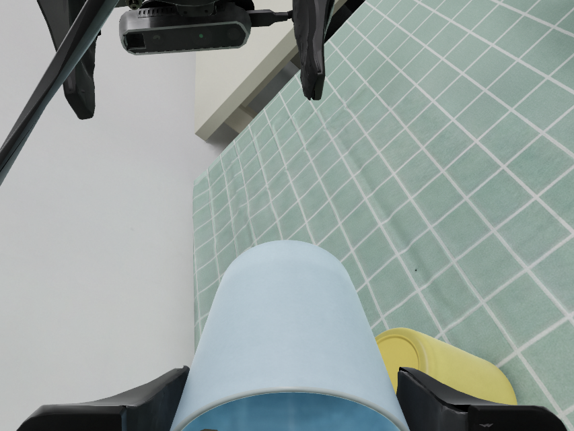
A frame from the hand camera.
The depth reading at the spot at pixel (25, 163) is sixty-three centimetres.
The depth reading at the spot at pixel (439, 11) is sixty-two centimetres.
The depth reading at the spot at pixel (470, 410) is eleven centimetres.
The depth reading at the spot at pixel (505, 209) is forty centimetres.
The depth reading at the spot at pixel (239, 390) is thirteen centimetres.
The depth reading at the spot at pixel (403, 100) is fifty-eight centimetres.
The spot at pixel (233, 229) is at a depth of seventy-three centimetres.
